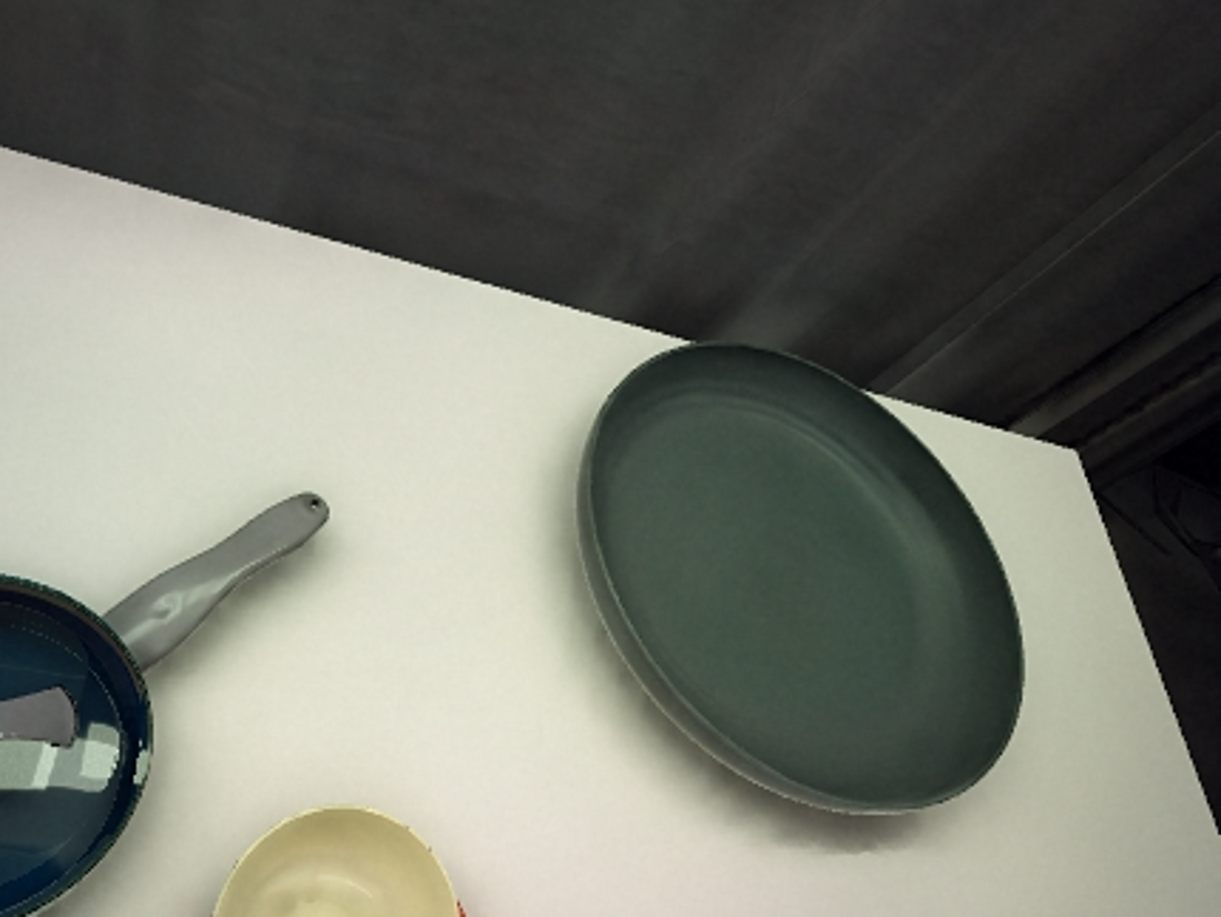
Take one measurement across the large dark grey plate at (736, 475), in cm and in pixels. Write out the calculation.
Physical size ~ 25.2 cm
Edge pixels: (610, 394), (987, 772)
Size in the image = sqrt((987 - 610)**2 + (772 - 394)**2) = 534 px
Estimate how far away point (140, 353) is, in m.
0.431
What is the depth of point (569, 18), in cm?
93.4
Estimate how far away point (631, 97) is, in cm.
102.6
